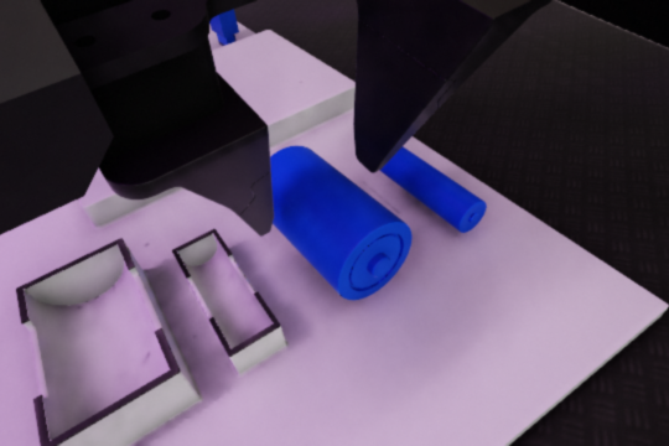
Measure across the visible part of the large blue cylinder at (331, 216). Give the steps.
True size ≈ 3.1 cm
Edge pixels: (298, 250), (360, 188)
Size in the image = √((360 − 298)² + (250 − 188)²) = 88 px
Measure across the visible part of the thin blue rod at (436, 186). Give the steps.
True size ≈ 1.4 cm
Edge pixels: (423, 204), (445, 175)
Size in the image = √((445 − 423)² + (204 − 175)²) = 36 px
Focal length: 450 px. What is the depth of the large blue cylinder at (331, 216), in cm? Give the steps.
Depth = focal length × true size ÷ size in the image = 450 × 3.1 ÷ 88 = 15.9 cm
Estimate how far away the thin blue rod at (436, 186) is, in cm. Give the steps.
Depth = focal length × true size ÷ size in the image = 450 × 1.4 ÷ 36 = 17.5 cm
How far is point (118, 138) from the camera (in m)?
0.075
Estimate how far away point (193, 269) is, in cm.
17.8
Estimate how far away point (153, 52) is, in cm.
6.5
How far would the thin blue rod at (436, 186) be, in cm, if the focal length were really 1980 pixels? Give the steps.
Depth = focal length × true size ÷ size in the image = 1980 × 1.4 ÷ 36 = 77.0 cm
